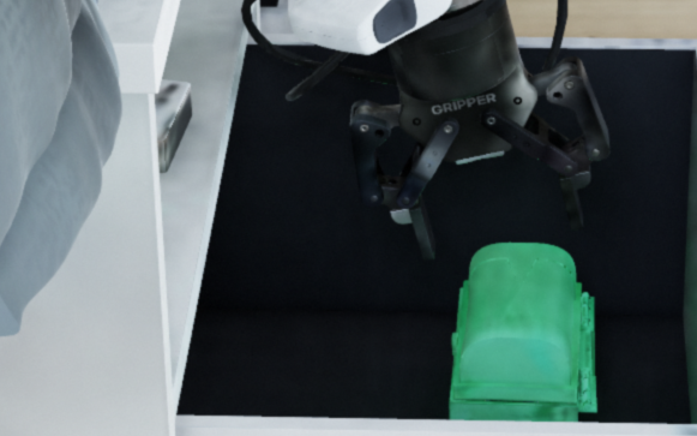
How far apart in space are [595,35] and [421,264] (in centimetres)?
80.0

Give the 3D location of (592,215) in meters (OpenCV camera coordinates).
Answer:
(0.160, -0.002, 2.050)

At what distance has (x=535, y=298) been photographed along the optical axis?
190.5cm

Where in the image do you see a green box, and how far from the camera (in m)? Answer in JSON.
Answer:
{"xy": [522, 300], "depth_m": 1.901}

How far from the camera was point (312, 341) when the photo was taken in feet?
6.754

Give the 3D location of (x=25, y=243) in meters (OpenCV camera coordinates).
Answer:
(-0.093, 0.007, 0.903)

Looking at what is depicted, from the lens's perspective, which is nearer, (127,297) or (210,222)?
(127,297)

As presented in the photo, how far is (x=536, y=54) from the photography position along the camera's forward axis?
78.69 inches

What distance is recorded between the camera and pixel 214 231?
2072 millimetres

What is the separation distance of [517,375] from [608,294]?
0.731 feet

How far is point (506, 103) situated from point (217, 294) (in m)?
0.336

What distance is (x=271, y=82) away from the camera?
6.622 ft

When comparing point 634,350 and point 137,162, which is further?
point 634,350

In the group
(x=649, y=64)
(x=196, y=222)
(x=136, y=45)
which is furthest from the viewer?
(x=649, y=64)

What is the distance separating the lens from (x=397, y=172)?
204.4 centimetres

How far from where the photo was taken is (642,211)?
6.716 feet

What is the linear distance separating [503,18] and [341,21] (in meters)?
0.109

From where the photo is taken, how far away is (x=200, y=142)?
1.796 metres
